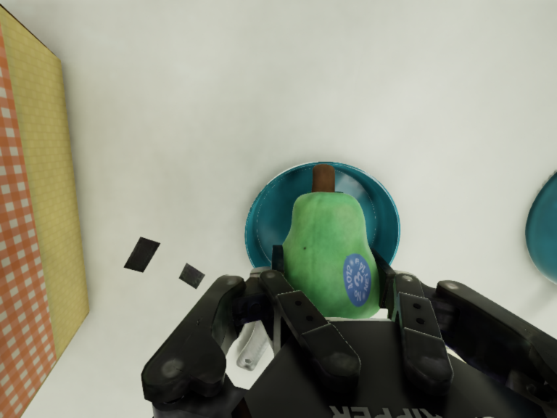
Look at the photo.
the surface at 444,202 camera range (inches) = 8.1
the surface at 20,392 depth (inches) = 6.3
depth to the surface at 149,144 (inches) = 7.8
the surface at 49,18 range from camera (inches) = 7.0
sensor-to-surface at 128,6 distance (inches) = 6.9
camera depth of the surface at 531,243 (inches) = 8.1
the surface at 149,144 distance from the surface at 274,136 (inches) = 4.0
straight-line distance the surface at 444,202 to the surface at 128,6 (inches) = 11.2
